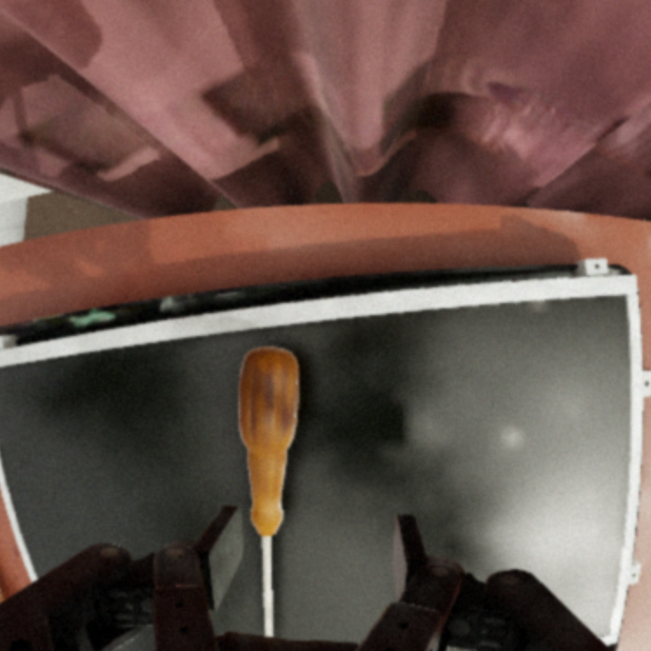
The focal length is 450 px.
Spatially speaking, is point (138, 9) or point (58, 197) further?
point (58, 197)

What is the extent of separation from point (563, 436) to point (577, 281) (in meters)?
0.086

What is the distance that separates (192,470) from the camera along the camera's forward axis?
23.9cm

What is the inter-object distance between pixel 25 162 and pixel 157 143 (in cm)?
14.5

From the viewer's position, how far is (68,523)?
0.251 meters

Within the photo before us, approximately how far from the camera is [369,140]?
9.59 inches

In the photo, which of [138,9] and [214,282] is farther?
[214,282]

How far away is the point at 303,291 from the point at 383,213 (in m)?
0.071

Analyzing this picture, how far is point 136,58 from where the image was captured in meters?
0.171

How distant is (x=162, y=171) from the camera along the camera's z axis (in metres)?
0.433

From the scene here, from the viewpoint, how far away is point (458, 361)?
0.221m

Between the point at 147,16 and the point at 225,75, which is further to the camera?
the point at 225,75

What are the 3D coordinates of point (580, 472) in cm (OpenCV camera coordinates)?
(14.4, 8.2, 21.3)

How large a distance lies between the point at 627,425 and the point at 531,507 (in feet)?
0.245

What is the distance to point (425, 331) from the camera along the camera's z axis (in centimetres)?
22.3

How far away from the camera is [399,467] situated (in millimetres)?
225

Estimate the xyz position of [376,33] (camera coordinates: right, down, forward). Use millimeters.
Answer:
(16, -109, 141)
